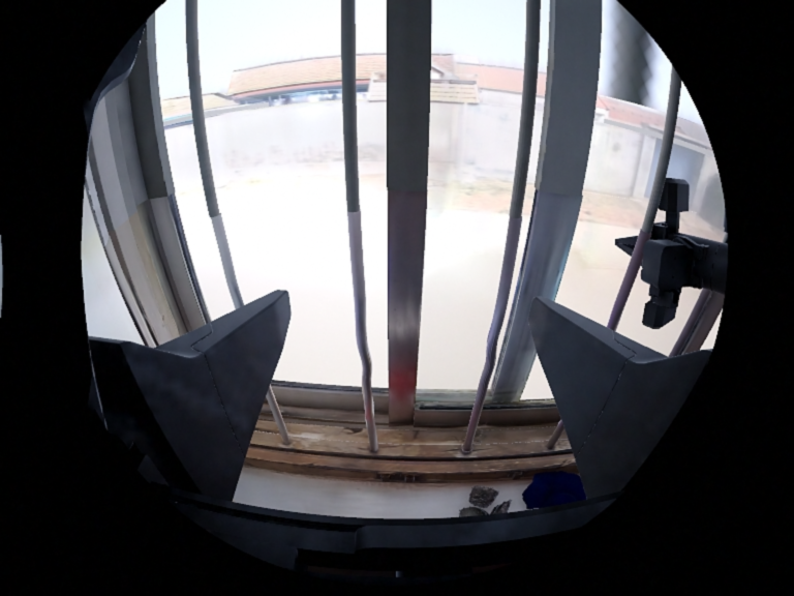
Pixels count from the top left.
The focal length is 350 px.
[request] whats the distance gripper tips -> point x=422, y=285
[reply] Point x=422, y=285 lies roughly 349 millimetres from the fingertips.
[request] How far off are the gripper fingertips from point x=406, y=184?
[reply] Distance from the fingertips to point x=406, y=184: 296 millimetres.
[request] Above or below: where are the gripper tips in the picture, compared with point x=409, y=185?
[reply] The gripper tips appear below point x=409, y=185 in the picture.
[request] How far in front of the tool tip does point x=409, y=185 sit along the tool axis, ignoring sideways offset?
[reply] Projected onto the approach axis, the distance from the fingertips to point x=409, y=185 comes to 295 millimetres.
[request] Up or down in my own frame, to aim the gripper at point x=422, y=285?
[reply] In the gripper frame, pointing straight at point x=422, y=285 requires the gripper to move down.
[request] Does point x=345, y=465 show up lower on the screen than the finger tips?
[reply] Yes.
